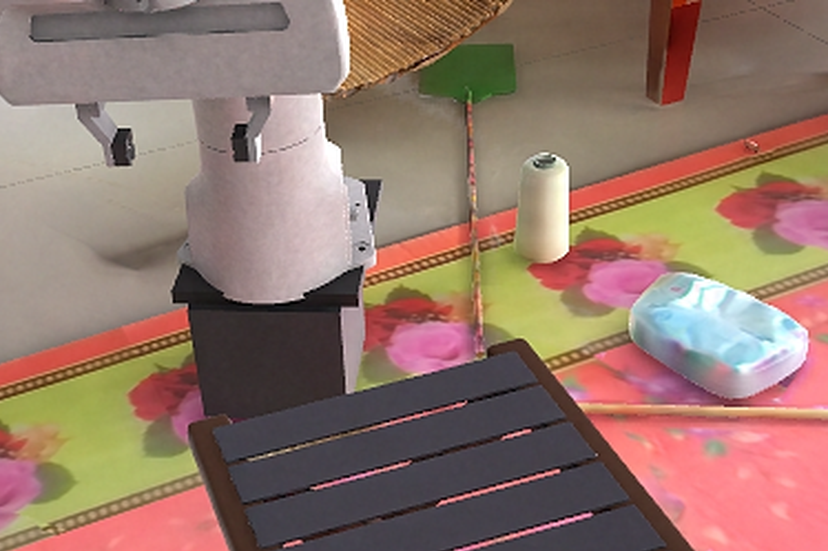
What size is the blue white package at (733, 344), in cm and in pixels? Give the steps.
Physical size ≈ 15.3 cm
Edge pixels: (640, 298), (790, 373)
Size in the image = √((790 − 640)² + (373 − 298)²) = 168 px
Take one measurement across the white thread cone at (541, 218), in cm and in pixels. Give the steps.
Physical size ≈ 11.5 cm
Edge pixels: (541, 154), (541, 263)
Size in the image = 263 − 154 = 109 px
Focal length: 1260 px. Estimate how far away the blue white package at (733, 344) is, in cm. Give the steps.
Distance = focal length × physical size / size in the image = 1260 × 15.3 / 168 = 114.8 cm
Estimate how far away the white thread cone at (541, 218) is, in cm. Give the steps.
Distance = focal length × physical size / size in the image = 1260 × 11.5 / 109 = 132.9 cm
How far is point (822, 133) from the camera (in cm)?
150.9
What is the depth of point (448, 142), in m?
1.598
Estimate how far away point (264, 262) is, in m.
1.102
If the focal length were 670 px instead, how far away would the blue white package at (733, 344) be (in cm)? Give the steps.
Distance = focal length × physical size / size in the image = 670 × 15.3 / 168 = 61.0 cm
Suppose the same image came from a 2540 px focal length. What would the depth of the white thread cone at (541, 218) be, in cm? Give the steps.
Distance = focal length × physical size / size in the image = 2540 × 11.5 / 109 = 268.0 cm
